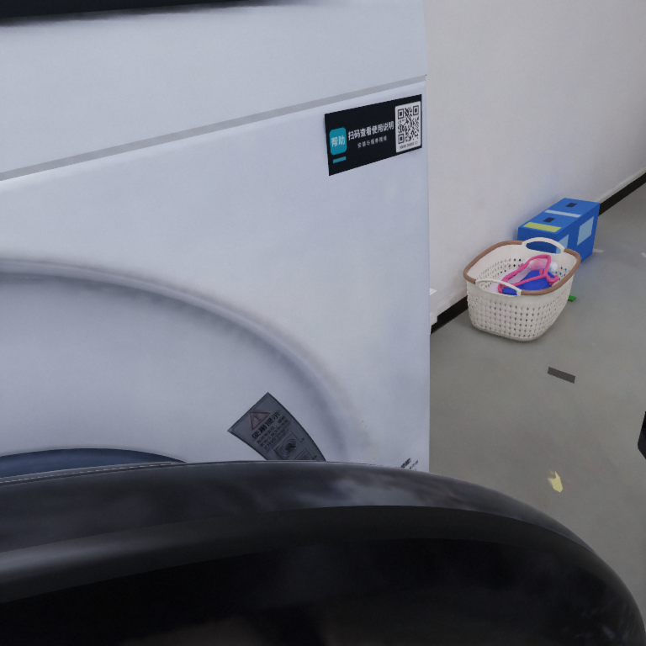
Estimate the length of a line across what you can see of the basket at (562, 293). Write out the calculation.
Actual size ≈ 26.7 cm
Edges: (465, 266), (566, 302)
Size in the image = √((566 − 465)² + (302 − 266)²) = 107 px
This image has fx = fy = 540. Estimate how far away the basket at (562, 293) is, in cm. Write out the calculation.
Distance from the camera = focal length × actual size ÷ size in the image = 540 × 26.7 ÷ 107 = 134.7 cm
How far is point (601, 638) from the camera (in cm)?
15.3
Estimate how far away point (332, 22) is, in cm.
21.7
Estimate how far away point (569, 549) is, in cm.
12.7
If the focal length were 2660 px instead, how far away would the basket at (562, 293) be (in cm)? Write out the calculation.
Distance from the camera = focal length × actual size ÷ size in the image = 2660 × 26.7 ÷ 107 = 663.8 cm
